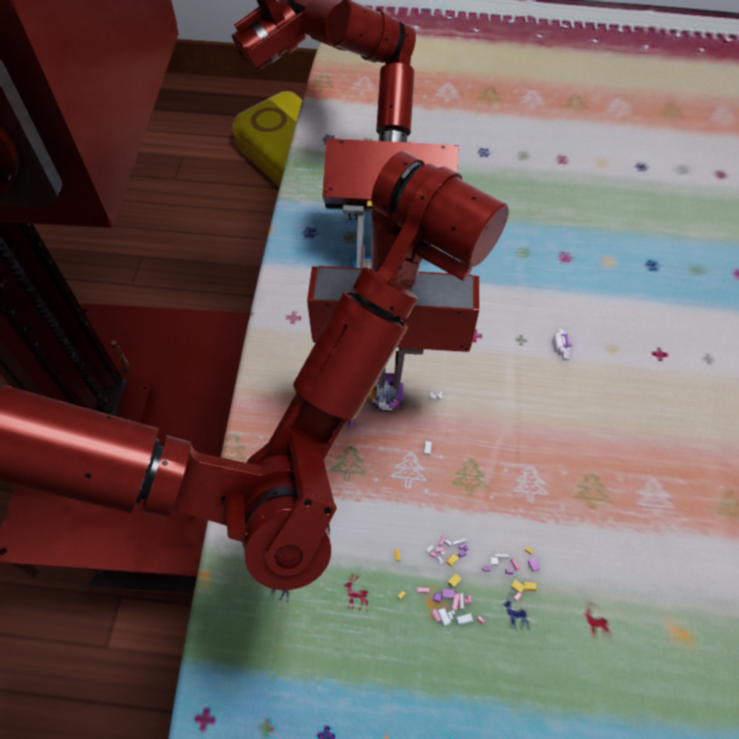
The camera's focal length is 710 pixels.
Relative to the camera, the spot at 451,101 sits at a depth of 1.151 meters.
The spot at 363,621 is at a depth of 0.729 meters.
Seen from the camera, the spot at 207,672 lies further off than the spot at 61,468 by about 0.213 meters.
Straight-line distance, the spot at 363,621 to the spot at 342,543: 0.085 meters.
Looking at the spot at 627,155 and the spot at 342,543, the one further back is the spot at 627,155.
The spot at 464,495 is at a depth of 0.801 meters.
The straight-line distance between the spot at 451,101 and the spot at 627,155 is 0.291 meters.
